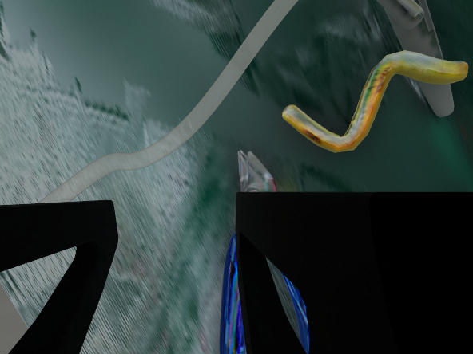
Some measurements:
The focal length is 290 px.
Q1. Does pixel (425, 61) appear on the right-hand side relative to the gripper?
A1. Yes.

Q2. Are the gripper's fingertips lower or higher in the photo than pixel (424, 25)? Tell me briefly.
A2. The gripper's fingertips are lower in the photo.

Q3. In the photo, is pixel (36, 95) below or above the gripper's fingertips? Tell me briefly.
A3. Pixel (36, 95) appears above the gripper's fingertips in the photo.

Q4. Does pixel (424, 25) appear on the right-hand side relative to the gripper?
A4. Yes.

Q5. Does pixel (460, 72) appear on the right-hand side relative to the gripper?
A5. Yes.

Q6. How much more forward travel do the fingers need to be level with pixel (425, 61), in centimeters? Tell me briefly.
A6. Approximately 4 cm.

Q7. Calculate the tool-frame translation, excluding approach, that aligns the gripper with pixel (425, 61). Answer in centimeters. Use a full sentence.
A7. Move the gripper 9 cm to the right and 5 cm up.

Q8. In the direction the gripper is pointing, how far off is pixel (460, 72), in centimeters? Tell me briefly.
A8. 4 cm in the pointing direction.

